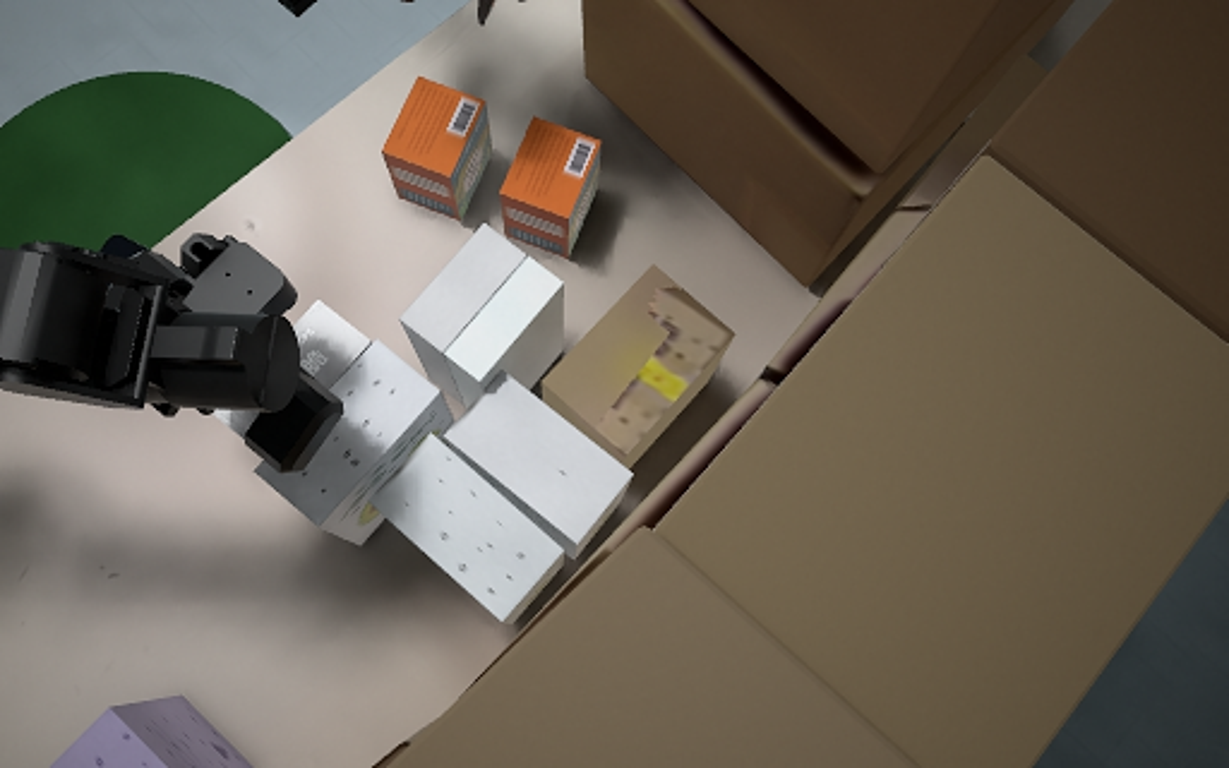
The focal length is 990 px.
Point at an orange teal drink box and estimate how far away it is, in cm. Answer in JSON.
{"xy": [454, 152], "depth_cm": 89.2}
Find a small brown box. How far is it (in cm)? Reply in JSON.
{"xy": [622, 404], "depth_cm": 78.3}
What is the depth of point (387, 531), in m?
0.904
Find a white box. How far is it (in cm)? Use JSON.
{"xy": [524, 313], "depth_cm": 76.4}
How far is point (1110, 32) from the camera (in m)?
0.573
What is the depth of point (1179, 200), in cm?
54.9
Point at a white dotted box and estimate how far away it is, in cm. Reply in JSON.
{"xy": [493, 534], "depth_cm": 74.6}
